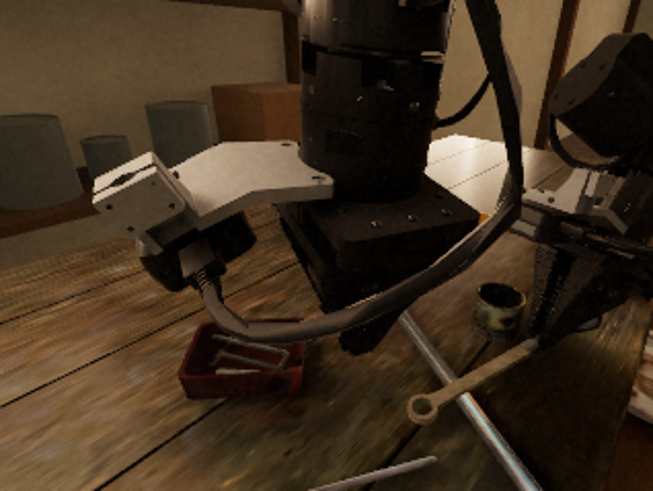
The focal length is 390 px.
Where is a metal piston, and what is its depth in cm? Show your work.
Position in the image: (506, 298)
Endpoints: (492, 340), (503, 283)
Size in the image = sqrt((503 - 492)^2 + (340 - 283)^2) = 58 px
Physical size ≈ 7.0 cm
Distance = focal length * physical size / size in the image = 390 * 7.0 / 58 = 47.1 cm
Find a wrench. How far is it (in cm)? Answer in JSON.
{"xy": [458, 389], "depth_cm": 29.2}
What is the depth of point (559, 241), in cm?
27.4
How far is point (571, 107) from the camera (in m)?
0.281
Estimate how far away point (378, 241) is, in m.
0.140
